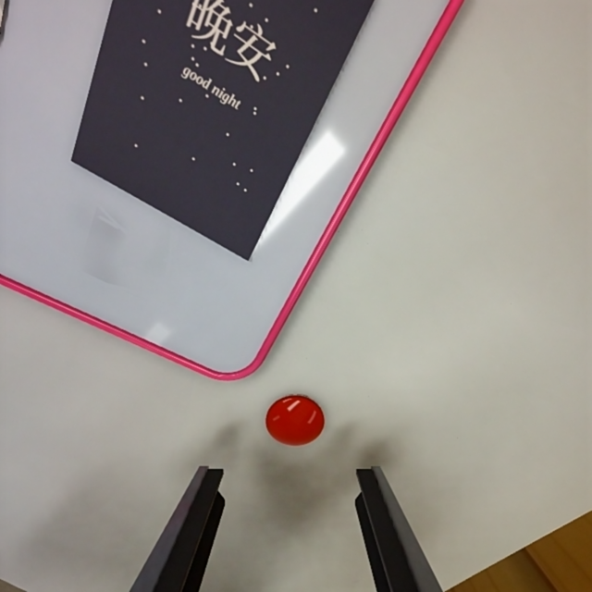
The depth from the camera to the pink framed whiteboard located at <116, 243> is 4.3in.
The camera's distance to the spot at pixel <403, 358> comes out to 5.3in.
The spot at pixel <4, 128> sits 3.8in from the camera.
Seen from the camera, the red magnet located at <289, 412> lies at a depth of 5.2in.
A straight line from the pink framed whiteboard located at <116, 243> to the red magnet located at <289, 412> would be 5.4in long.
